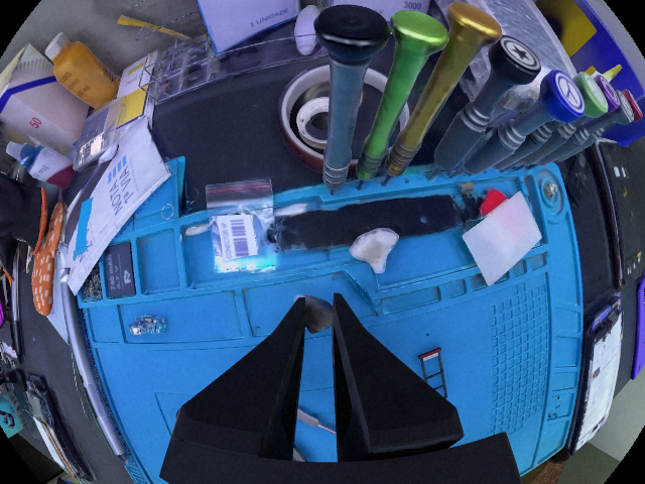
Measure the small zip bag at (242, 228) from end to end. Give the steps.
Actual size ≈ 4.5 cm
Opposite edges: (237, 181), (246, 255)
Apparent size = √((246 − 237)² + (255 − 181)²) = 75 px
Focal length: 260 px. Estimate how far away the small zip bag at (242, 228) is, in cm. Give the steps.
Depth = focal length × actual size / apparent size = 260 × 4.5 / 75 = 15.6 cm
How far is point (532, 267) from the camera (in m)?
0.15
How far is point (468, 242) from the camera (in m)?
0.14
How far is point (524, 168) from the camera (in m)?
0.15
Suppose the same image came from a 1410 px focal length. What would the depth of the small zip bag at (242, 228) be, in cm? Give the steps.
Depth = focal length × actual size / apparent size = 1410 × 4.5 / 75 = 84.6 cm
